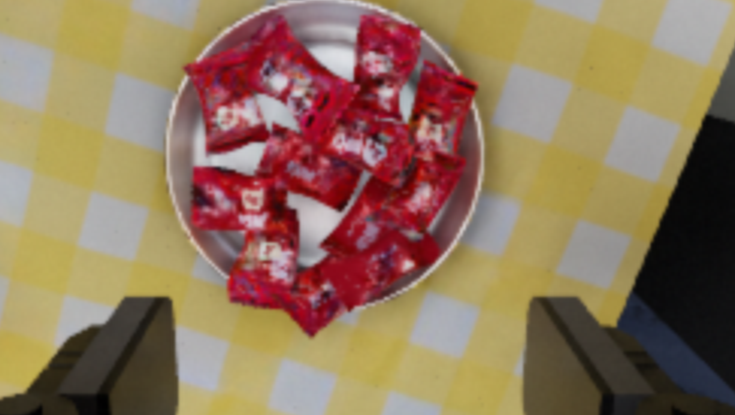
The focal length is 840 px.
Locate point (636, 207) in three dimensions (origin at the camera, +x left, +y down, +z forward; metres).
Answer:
(-0.124, 0.001, 0.391)

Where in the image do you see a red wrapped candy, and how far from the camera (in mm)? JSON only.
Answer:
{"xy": [273, 46], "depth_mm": 353}

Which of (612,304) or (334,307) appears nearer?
(334,307)

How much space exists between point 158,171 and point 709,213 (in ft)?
1.248

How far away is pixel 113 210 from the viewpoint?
382 mm

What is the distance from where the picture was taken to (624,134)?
383mm

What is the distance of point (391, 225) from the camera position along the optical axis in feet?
1.220

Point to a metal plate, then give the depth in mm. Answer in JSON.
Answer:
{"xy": [176, 165], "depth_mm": 365}

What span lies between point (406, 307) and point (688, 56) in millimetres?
167

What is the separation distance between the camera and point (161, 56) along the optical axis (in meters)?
0.366

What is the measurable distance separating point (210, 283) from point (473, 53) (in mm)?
160

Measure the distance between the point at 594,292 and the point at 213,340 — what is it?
0.604ft

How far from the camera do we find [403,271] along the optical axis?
1.210 feet

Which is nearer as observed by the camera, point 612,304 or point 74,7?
point 74,7

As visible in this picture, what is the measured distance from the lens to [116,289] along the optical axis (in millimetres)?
390

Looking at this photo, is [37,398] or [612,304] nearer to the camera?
[37,398]

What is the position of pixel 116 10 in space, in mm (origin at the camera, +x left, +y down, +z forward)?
(108, -84, 361)

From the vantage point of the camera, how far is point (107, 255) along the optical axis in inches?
15.22

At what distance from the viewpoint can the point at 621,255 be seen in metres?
0.396
